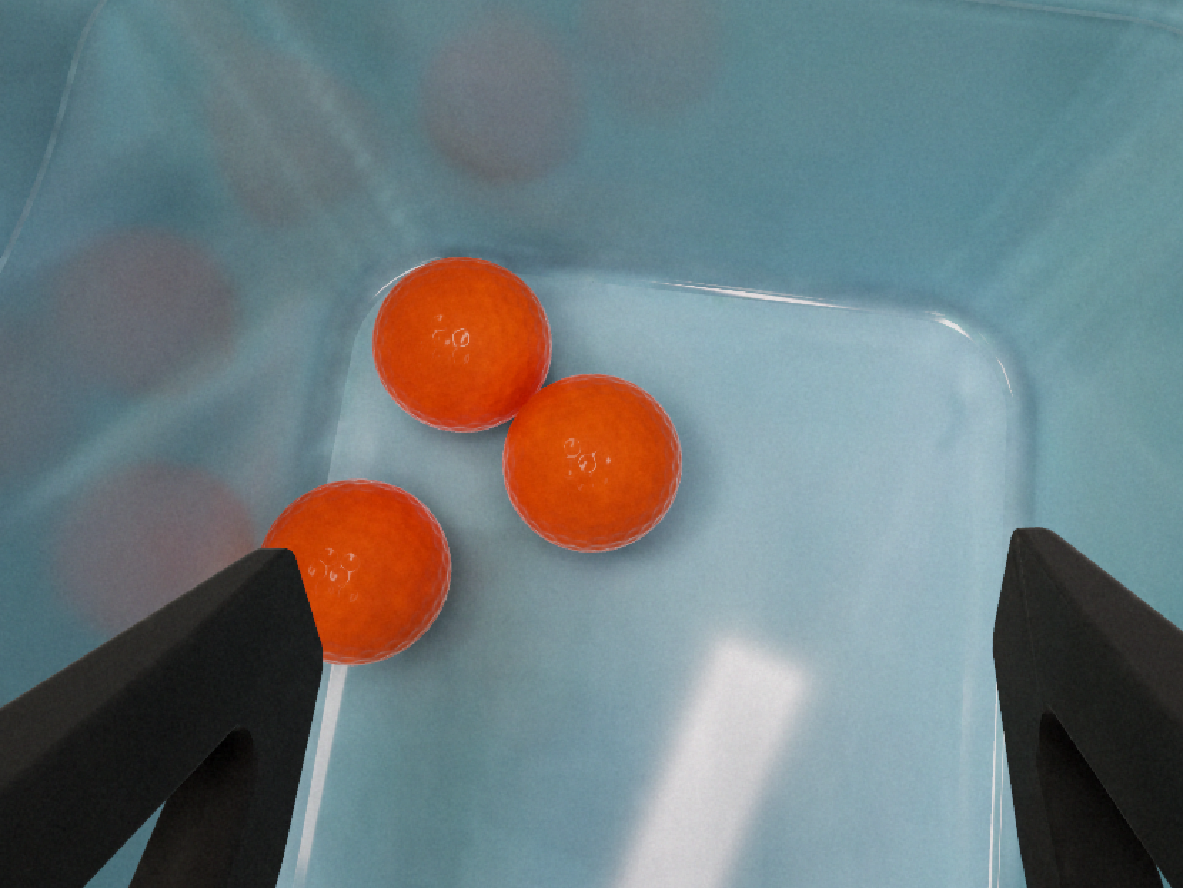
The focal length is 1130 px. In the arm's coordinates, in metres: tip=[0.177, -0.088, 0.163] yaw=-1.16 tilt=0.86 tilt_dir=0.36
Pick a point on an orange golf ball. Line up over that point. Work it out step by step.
Orange golf ball: pixel (584, 443)
Going straight down, the gripper lands at: (657, 659)
Gap right in the image ~ -0.017 m
Gap up in the image ~ 0.046 m
Image right, in the arm's axes = (cos(yaw), sin(yaw)) = (cos(-1.16), sin(-1.16)) = (0.399, -0.917)
Image up, in the arm's axes = (-sin(yaw), cos(yaw)) = (0.917, 0.399)
Move = gap right * image right + gap up * image up = -0.017 * (0.399, -0.917) + 0.046 * (0.917, 0.399) = (0.035, 0.034) m
Target = tip + move = (0.177, -0.088) + (0.035, 0.034) = (0.212, -0.054) m
Distance to move = sqrt(0.035**2 + 0.034**2) = 0.049 m
Lined up before the move (within 0.02 m)? 0.049 >= 0.02, so no
